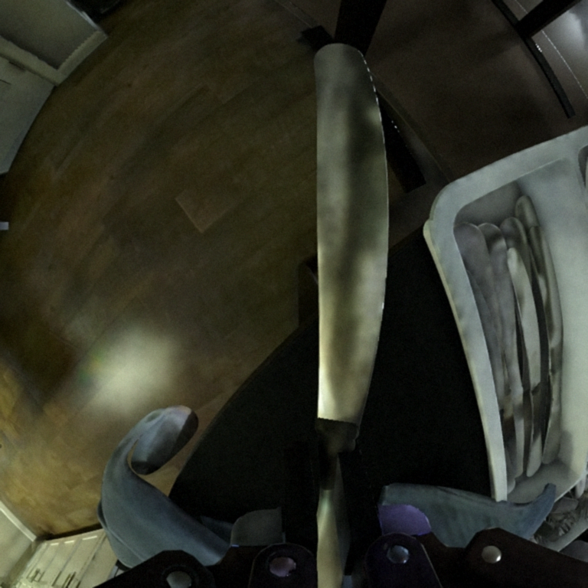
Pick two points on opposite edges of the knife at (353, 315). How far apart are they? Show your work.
Physical size ≈ 1.5 cm
Endpoints: (319, 315), (381, 315)
Size in pixels = 381 − 319 = 62 px
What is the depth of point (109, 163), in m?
0.808
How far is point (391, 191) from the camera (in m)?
0.825
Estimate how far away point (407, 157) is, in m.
0.784
